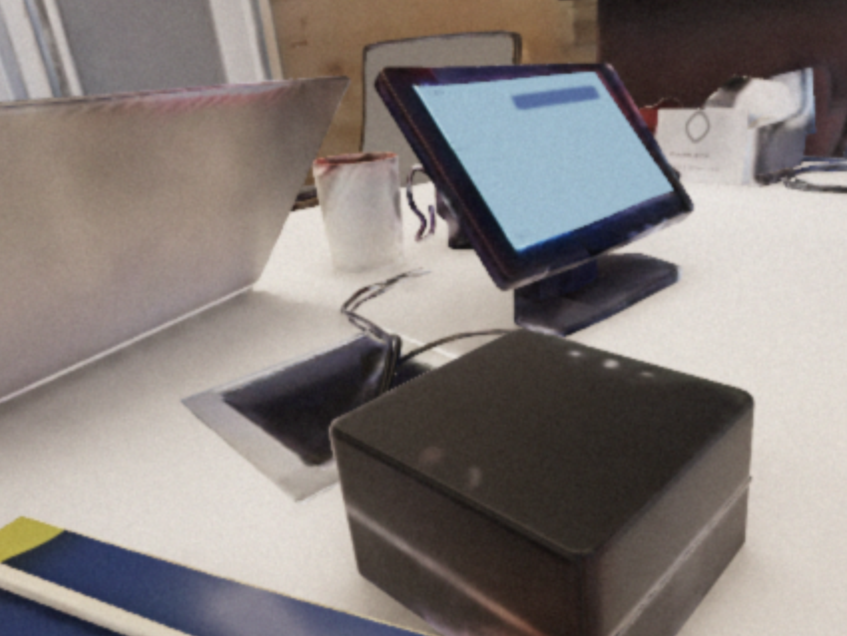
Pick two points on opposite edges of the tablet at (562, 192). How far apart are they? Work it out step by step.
Actual span ≈ 22.1 cm
Edges: (486, 66), (631, 306)
Span in the image = sqrt((631 - 486)^2 + (306 - 66)^2) = 280 px
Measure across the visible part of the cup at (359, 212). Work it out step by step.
Actual span ≈ 7.9 cm
Edges: (322, 216), (402, 209)
Span in the image = sqrt((402 - 322)^2 + (216 - 209)^2) = 80 px
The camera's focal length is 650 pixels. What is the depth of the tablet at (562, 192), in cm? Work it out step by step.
Depth = focal length * actual span / span in the image = 650 * 22.1 / 280 = 51.3 cm
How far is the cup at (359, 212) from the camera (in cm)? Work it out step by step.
Depth = focal length * actual span / span in the image = 650 * 7.9 / 80 = 64.2 cm
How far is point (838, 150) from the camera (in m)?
1.072
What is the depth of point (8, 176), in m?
0.309
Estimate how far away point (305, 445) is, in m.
0.361
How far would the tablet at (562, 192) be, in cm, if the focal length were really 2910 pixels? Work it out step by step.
Depth = focal length * actual span / span in the image = 2910 * 22.1 / 280 = 229.7 cm
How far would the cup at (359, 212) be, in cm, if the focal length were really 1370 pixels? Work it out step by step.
Depth = focal length * actual span / span in the image = 1370 * 7.9 / 80 = 135.3 cm
